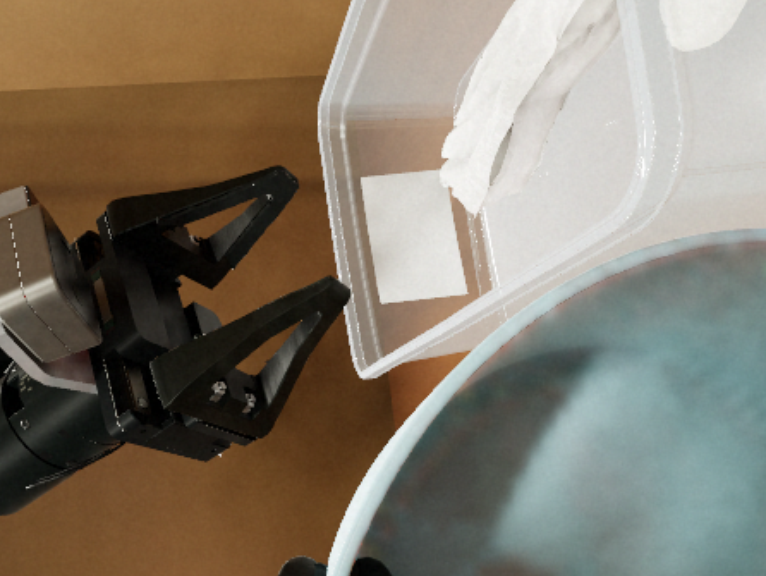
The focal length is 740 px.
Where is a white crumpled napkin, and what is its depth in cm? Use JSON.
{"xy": [567, 35], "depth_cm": 31.3}
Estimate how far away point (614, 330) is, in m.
0.119
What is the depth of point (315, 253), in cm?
77.8
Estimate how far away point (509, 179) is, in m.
0.397
